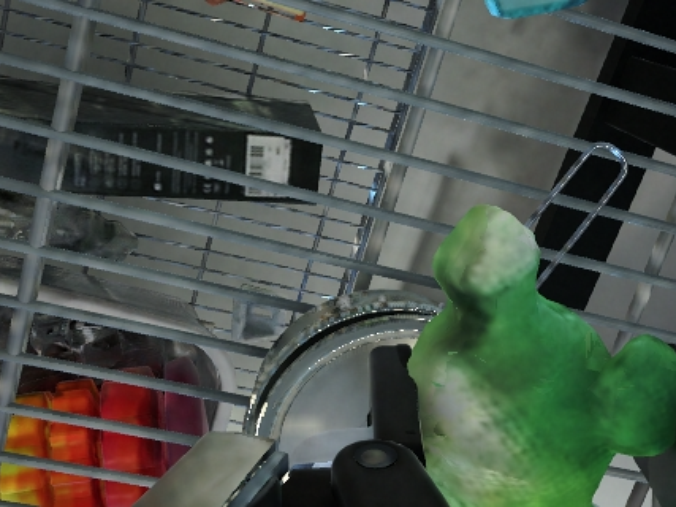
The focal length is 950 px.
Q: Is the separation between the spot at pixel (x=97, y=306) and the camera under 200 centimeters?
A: Yes.
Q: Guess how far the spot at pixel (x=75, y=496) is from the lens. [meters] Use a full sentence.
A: Along the camera's viewing axis, the spot at pixel (x=75, y=496) is 0.728 meters out.
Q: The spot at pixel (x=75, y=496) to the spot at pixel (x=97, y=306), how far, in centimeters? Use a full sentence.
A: The spot at pixel (x=75, y=496) and the spot at pixel (x=97, y=306) sit about 15.7 centimeters from each other.
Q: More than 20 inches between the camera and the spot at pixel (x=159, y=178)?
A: Yes.
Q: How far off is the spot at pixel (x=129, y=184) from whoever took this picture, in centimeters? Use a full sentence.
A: The camera sees the spot at pixel (x=129, y=184) at a depth of 78.0 centimeters.
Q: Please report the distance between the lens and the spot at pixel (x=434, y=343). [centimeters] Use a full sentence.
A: In camera coordinates, the spot at pixel (x=434, y=343) has a depth of 15.0 centimeters.
